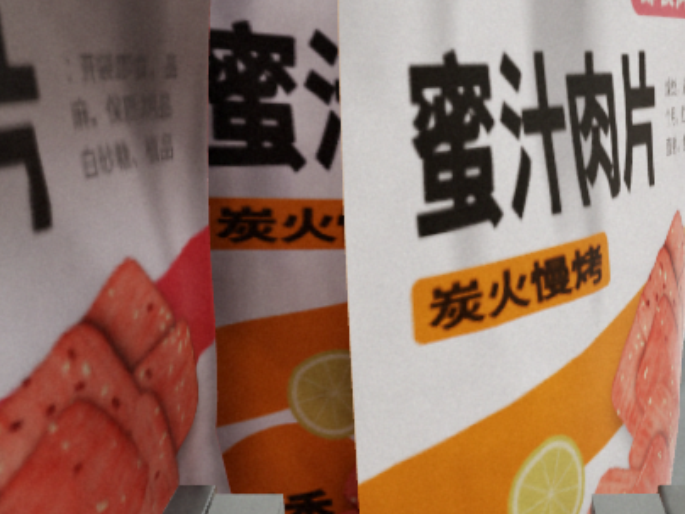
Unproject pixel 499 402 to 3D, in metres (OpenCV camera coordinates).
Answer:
(0.026, 0.025, 0.163)

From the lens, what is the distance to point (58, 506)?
0.450ft

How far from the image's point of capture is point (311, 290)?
0.21 m

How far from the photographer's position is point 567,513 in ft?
0.58

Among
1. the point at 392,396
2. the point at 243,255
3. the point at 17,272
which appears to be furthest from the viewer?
the point at 243,255

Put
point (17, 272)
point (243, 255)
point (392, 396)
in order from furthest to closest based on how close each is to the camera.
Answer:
point (243, 255) → point (392, 396) → point (17, 272)

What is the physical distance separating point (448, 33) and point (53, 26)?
0.184 ft

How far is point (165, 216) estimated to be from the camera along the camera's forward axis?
0.16 meters

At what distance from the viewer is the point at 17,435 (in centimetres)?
13.1

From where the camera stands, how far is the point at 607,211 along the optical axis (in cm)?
18.8

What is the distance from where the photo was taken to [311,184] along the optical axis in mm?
206

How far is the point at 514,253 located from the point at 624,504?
68mm

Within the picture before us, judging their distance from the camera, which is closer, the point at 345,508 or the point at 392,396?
the point at 392,396

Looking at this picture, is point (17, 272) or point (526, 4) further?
point (526, 4)

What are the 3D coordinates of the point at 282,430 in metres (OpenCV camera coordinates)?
(-0.013, 0.038, 0.216)

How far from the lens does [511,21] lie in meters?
0.16

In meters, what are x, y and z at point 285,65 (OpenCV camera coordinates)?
(-0.011, -0.038, 0.202)

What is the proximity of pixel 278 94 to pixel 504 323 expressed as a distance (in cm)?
7.1

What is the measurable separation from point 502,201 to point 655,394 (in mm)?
71

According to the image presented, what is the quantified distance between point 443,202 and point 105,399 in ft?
0.19

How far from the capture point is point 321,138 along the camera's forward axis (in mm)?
206

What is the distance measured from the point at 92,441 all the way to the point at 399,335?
0.154 feet
